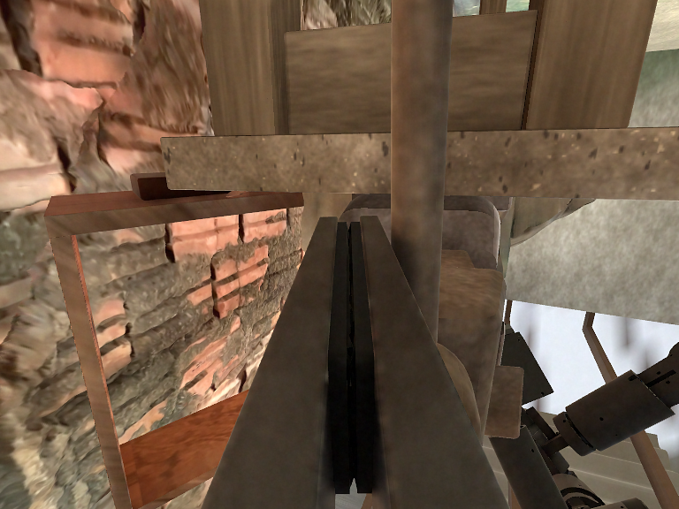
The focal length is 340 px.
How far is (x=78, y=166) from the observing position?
1.484 feet

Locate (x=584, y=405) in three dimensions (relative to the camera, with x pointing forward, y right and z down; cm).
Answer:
(55.2, 39.9, 24.5)

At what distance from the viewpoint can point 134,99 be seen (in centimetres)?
50.4

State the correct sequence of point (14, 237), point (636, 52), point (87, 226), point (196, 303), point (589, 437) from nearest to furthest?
1. point (636, 52)
2. point (87, 226)
3. point (14, 237)
4. point (589, 437)
5. point (196, 303)

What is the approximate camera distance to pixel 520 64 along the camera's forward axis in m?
0.185

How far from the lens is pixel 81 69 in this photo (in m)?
0.436

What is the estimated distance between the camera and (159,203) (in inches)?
12.21

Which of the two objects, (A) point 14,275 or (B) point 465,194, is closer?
(B) point 465,194

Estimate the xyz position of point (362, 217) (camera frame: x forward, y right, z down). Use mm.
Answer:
(74, 5, -8)

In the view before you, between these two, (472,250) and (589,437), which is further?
(589,437)

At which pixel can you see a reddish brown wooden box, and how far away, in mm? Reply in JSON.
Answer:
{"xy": [146, 465], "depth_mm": 428}

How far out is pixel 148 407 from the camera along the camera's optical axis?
0.606m

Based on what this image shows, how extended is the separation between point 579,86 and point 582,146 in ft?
0.132

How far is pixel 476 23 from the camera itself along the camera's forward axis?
7.24 inches

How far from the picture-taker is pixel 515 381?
0.460 ft

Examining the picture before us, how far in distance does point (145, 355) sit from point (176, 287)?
0.125 meters

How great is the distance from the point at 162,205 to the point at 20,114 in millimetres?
240

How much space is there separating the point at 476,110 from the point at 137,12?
541 mm
